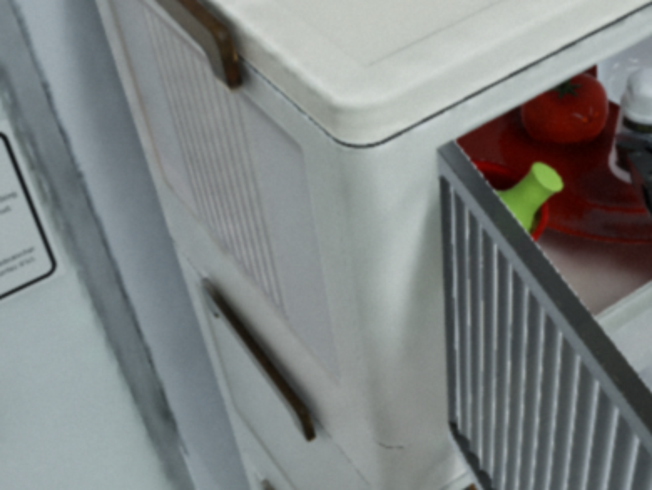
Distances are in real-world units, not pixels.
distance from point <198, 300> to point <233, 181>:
25 cm.
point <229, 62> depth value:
41 cm.
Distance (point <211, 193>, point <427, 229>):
19 cm.
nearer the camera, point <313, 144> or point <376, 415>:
Point <313, 144>.
